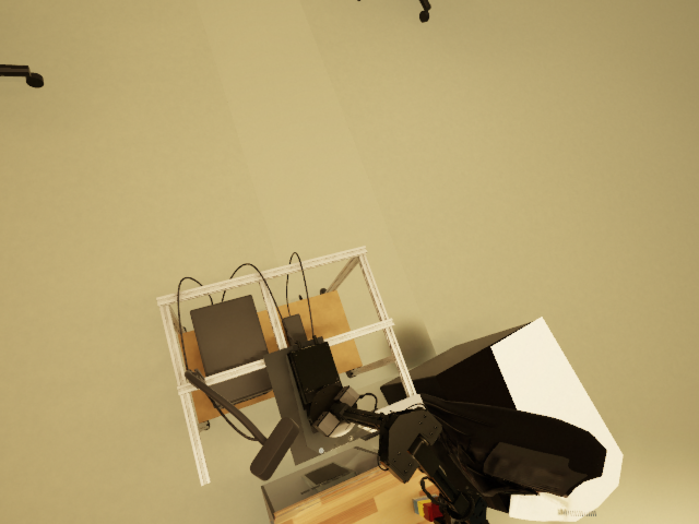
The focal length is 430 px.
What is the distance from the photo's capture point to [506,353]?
1242 millimetres

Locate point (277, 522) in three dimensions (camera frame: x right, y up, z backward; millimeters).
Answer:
(-153, -559, -918)

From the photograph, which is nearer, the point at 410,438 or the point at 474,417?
the point at 410,438

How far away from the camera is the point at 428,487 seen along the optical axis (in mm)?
1020

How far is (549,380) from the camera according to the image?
124.8 centimetres

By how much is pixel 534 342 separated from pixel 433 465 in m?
0.746

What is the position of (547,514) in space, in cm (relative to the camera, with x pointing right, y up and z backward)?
(51.7, -66.0, -111.7)

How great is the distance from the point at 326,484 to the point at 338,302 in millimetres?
600

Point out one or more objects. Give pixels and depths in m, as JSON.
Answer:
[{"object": "black jacket", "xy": [524, 442], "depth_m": 1.137}]

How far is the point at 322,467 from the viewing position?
1.280 m

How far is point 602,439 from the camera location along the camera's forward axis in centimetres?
122.8

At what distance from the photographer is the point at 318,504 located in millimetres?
949

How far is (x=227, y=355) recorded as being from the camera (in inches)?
42.00

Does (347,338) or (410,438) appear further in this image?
(347,338)

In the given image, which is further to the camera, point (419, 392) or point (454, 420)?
point (419, 392)

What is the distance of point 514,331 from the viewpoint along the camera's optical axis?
1.278 meters

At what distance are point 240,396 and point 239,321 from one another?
18.6 cm

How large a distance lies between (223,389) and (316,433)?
254mm
